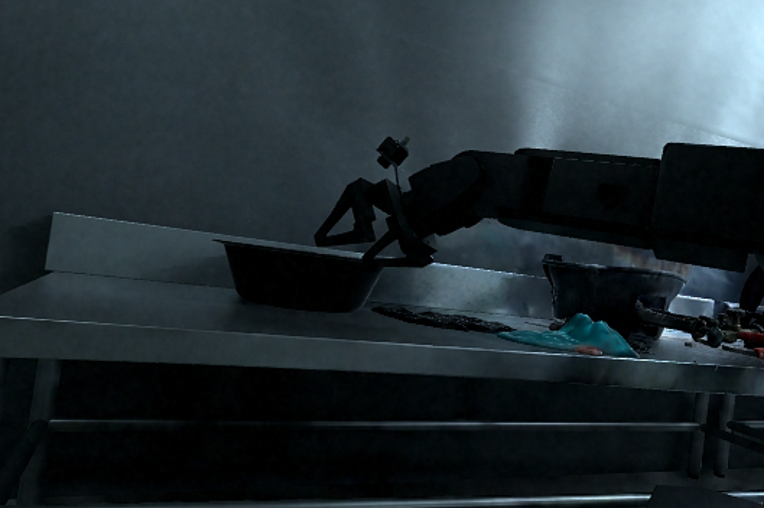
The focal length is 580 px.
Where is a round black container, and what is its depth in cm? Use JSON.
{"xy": [344, 285], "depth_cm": 102.4}
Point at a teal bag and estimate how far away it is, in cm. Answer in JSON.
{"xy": [588, 339], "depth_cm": 97.3}
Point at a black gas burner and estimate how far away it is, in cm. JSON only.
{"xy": [591, 287], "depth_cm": 133.9}
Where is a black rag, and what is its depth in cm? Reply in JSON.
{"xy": [444, 321], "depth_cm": 107.8}
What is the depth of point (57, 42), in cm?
113.8
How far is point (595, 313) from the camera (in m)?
1.342
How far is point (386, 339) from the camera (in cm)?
79.5
